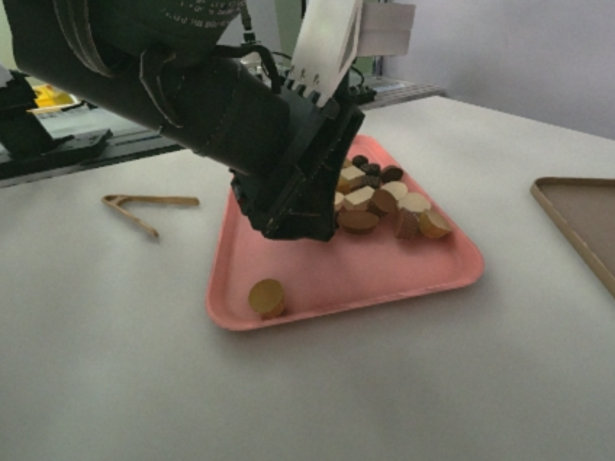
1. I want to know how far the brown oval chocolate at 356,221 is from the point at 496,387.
152 millimetres
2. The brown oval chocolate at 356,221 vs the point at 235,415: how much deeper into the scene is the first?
88 millimetres
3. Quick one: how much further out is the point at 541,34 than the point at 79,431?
269 millimetres
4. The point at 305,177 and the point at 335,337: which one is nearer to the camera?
the point at 305,177
